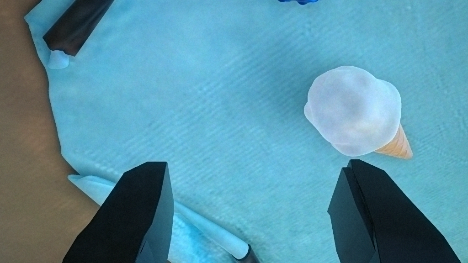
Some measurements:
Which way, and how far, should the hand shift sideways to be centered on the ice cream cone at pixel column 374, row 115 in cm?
right by 5.7 cm
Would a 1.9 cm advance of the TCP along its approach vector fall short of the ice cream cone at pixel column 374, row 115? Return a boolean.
true
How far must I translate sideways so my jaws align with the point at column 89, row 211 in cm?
left by 9.8 cm
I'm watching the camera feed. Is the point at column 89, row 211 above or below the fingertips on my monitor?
below
